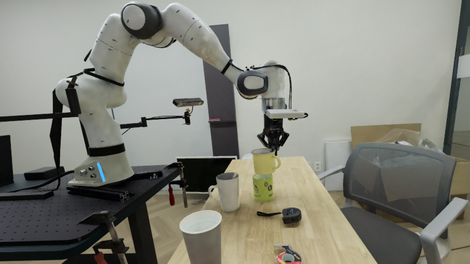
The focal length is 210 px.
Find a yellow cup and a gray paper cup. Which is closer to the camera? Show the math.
Yellow cup: pixel (266, 164), depth ~ 77.5 cm
Gray paper cup: pixel (207, 248), depth ~ 43.8 cm
Depths: 43.8 < 77.5
Closer: gray paper cup
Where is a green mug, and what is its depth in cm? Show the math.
Position in the image: (259, 189)
Edges: (252, 188), (273, 187)
Size in pixels = sqrt((273 - 252)**2 + (188 - 187)**2) = 21 px
Actual size ~ 8.3 cm
Depth = focal length * actual size / size in pixels = 210 * 8.3 / 21 = 83.0 cm
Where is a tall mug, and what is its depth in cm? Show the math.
Position in the image: (229, 186)
Edges: (223, 173), (223, 210)
Size in pixels = 210 - 173 = 37 px
Actual size ~ 13.9 cm
Depth = focal length * actual size / size in pixels = 210 * 13.9 / 37 = 78.9 cm
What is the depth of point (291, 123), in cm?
236.9
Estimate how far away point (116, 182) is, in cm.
81.5
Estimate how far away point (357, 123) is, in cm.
231.7
